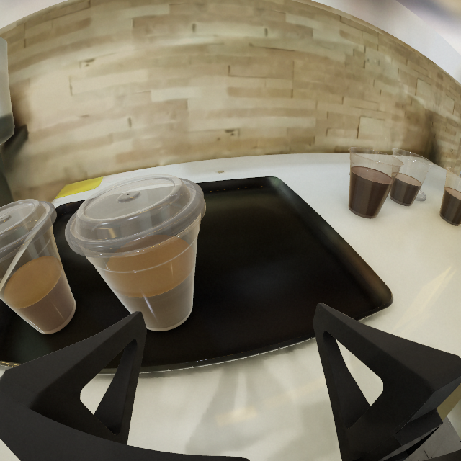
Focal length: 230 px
Query: The clear plastic lid located at (140, 214): how far above or below the gripper axis, as the wrist camera sees it (cm)? Just the number. Count up as positive.
Result: 4.9
Query: Gripper aimed at the spot at (271, 287), within 2.6 cm?
Result: nope
Query: Align with the clear plastic lid located at (140, 214): left or right?
Result: left
Query: How far to go forward till I'm level with the clear plastic lid located at (140, 214) (cm)? Just the number.
Result: 1.9
Query: Is the robot's tool lined up with the spot at (253, 216), allowing 1.9 cm of error?
Result: nope
Query: Is the spot at (361, 308) rightward of where the gripper currently is?
Result: yep
Query: what's the forward distance to the spot at (271, 287) from the fingertips along the approach axis
I need it in cm. Just the number.
Result: 9.3
